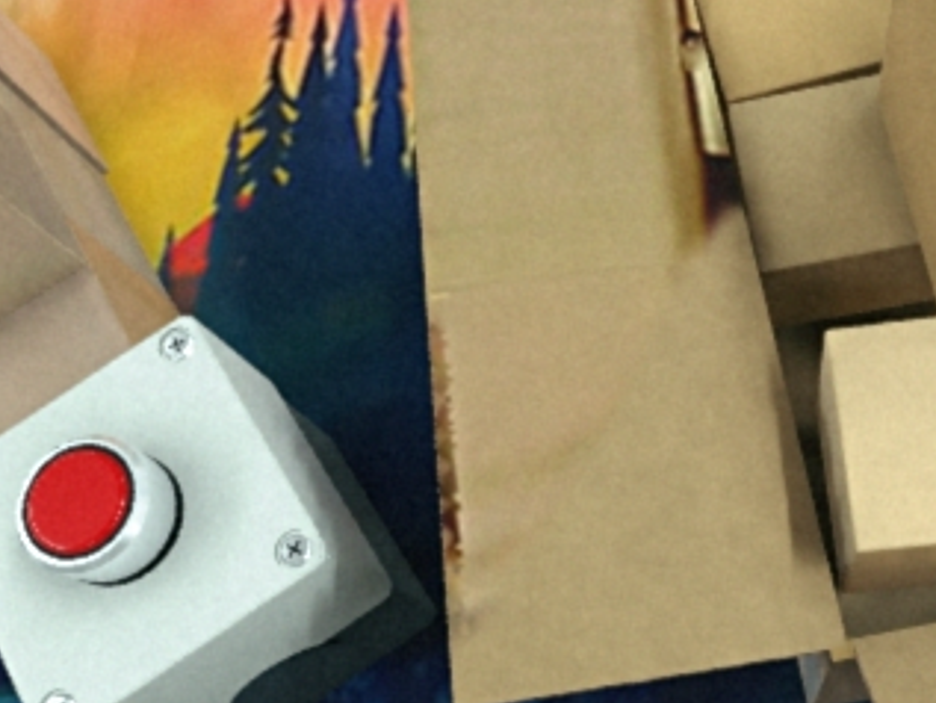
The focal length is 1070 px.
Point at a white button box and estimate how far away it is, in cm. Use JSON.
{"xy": [122, 521], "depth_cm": 22.0}
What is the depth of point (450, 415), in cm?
18.5
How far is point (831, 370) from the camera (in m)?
0.18
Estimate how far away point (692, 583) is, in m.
0.18
